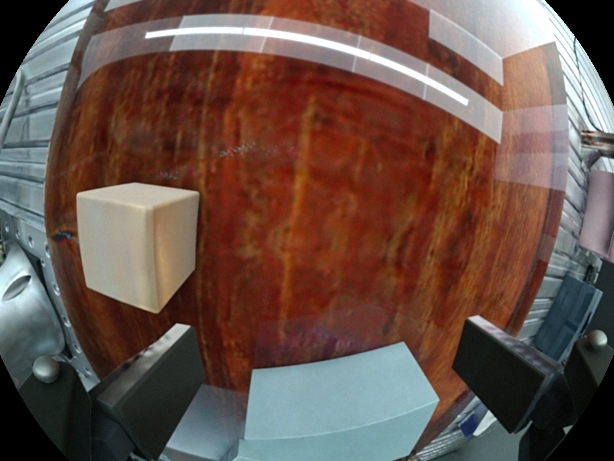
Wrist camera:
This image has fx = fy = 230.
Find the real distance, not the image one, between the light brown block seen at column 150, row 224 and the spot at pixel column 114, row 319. 16.4 centimetres
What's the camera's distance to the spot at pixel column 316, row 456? 12.5 centimetres
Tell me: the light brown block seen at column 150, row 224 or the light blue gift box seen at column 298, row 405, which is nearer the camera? The light brown block
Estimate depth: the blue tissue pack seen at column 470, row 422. 26.7 centimetres
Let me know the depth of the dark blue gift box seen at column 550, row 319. 21.9 centimetres
